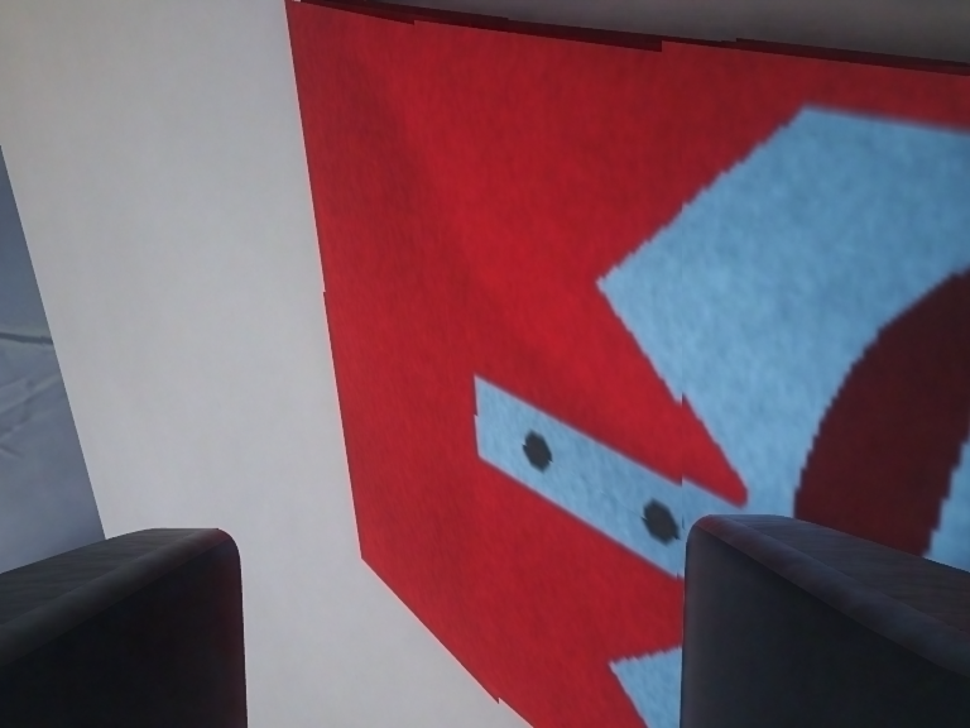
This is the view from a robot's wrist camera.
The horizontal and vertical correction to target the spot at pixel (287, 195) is 6cm left and 3cm up.
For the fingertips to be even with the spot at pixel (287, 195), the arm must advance 28cm.
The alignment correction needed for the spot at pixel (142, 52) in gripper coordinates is 13cm left and 8cm up.
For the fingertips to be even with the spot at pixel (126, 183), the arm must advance 41cm.
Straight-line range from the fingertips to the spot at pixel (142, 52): 38cm.
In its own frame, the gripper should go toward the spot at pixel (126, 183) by 15cm left and 4cm up.
